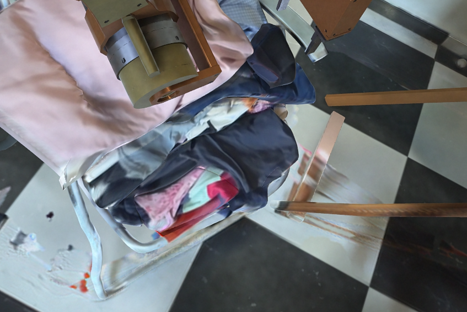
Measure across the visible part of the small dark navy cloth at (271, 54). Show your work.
Actual span ≈ 7.8 cm
Opposite edges: (250, 65), (289, 47)
Apparent span = sqrt((289 - 250)^2 + (65 - 47)^2) = 43 px
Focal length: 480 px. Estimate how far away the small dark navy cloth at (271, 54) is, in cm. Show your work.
Depth = focal length * actual span / apparent span = 480 * 7.8 / 43 = 87.1 cm
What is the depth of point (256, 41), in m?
0.84
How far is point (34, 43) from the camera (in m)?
0.69
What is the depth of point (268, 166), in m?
0.91
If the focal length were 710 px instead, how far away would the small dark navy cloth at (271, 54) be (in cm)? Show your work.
Depth = focal length * actual span / apparent span = 710 * 7.8 / 43 = 128.8 cm
